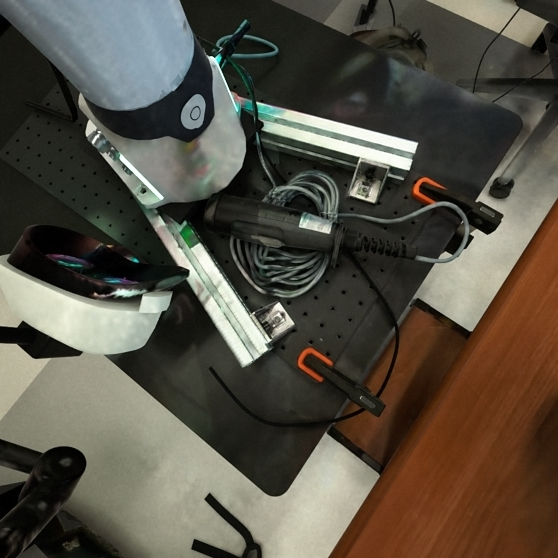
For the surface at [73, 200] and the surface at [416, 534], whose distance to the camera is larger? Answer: the surface at [73, 200]
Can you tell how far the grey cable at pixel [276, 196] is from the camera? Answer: approx. 414 mm
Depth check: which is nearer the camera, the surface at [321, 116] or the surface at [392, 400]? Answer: the surface at [321, 116]
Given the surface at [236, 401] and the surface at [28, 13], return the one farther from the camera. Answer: the surface at [236, 401]
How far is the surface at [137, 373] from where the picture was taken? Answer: approx. 420 mm
